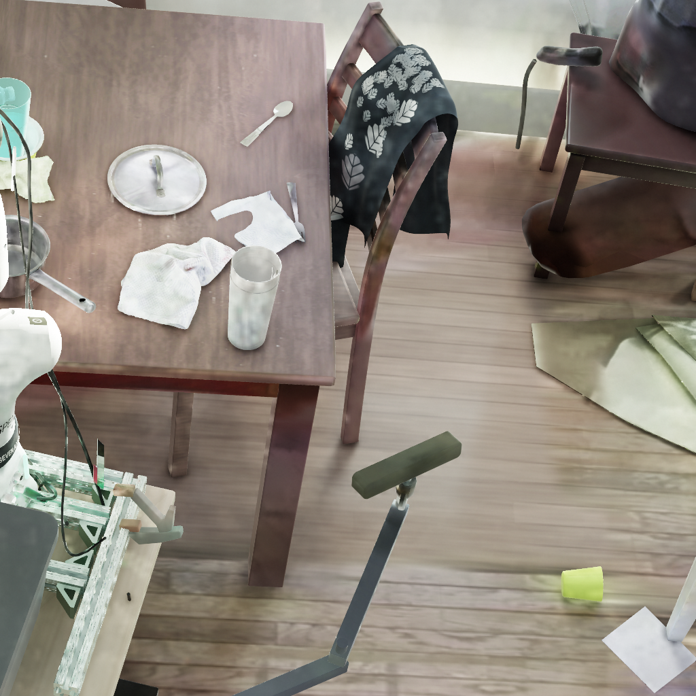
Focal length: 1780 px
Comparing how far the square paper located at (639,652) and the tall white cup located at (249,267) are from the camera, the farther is the square paper.
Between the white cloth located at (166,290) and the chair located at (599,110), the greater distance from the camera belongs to the chair.
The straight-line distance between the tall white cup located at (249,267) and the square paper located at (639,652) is 4.3ft.
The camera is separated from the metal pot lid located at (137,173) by 11.5ft.
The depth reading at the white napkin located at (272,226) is 11.4ft.
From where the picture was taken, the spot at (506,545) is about 13.1ft away.
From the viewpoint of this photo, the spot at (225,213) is 11.4ft away.
